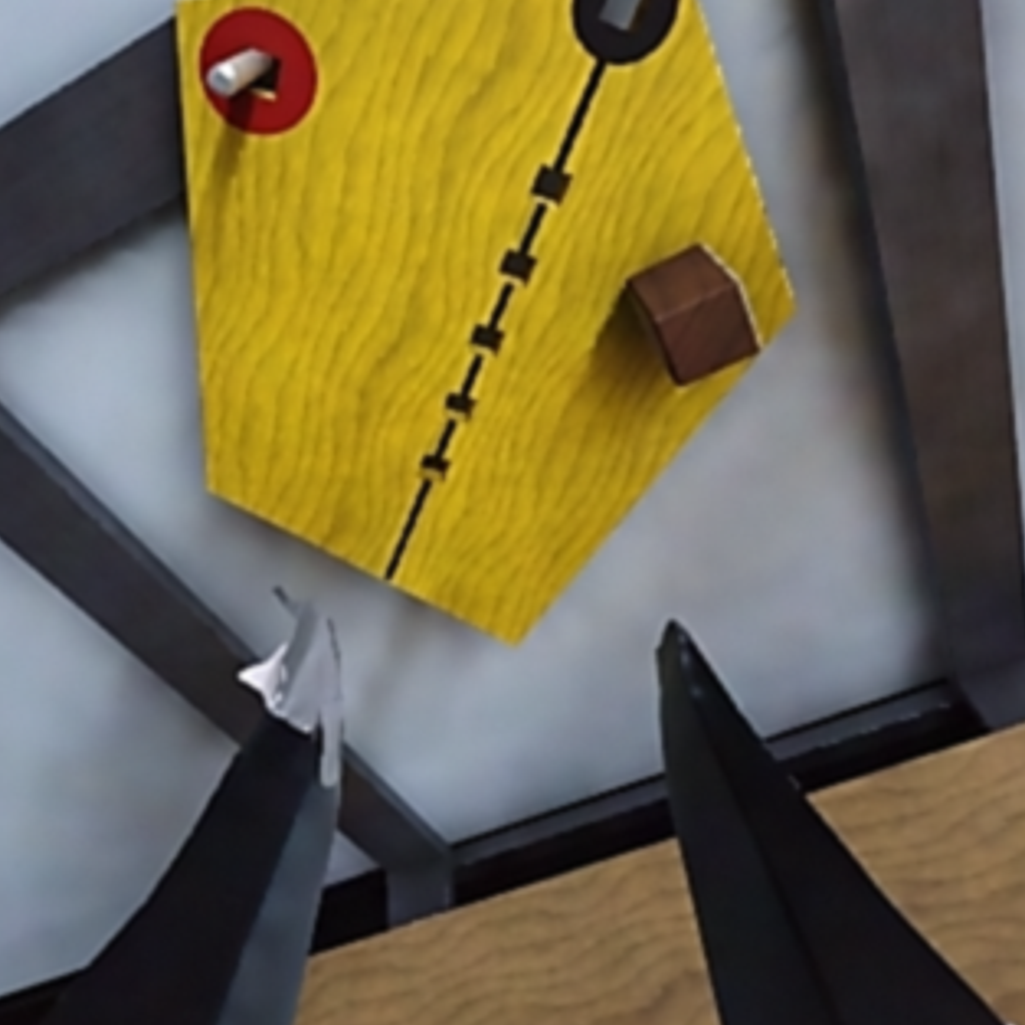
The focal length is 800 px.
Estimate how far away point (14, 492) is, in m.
0.234
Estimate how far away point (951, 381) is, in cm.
23.5
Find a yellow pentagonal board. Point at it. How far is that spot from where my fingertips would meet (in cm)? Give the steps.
Where the fingertips would meet: at (495, 658), depth ≈ 12.1 cm
Yellow pentagonal board: at (404, 191), depth ≈ 17.9 cm
Forward = object depth - fingertip depth = 17.9 - 12.1 = 5.8 cm
Right of the fingertips ≈ -1.7 cm
Down from the fingertips ≈ -8.9 cm
Total distance = sqrt(forward^2 + right^2 + down^2) = sqrt(5.8^2 + (-1.7)^2 + (-8.9)^2) = 10.8 cm
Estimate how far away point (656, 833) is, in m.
0.352
